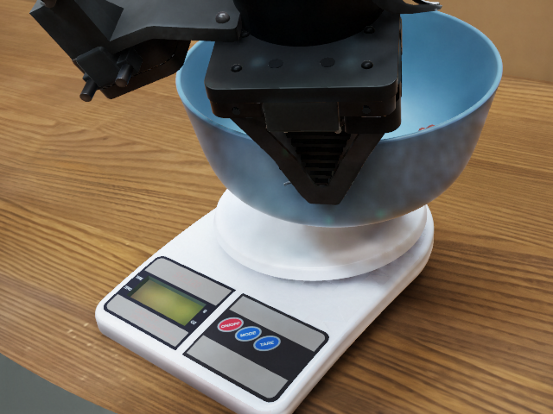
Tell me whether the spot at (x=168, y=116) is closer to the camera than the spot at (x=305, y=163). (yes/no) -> No
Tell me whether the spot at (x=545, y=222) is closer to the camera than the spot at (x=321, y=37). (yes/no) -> No
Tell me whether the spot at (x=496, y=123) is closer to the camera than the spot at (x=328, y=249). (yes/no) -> No
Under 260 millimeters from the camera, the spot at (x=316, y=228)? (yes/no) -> No
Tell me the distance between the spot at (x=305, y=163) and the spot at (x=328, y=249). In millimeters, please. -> I get 156 millimeters.
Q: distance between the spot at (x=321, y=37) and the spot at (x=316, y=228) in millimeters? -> The distance is about 252 millimeters.
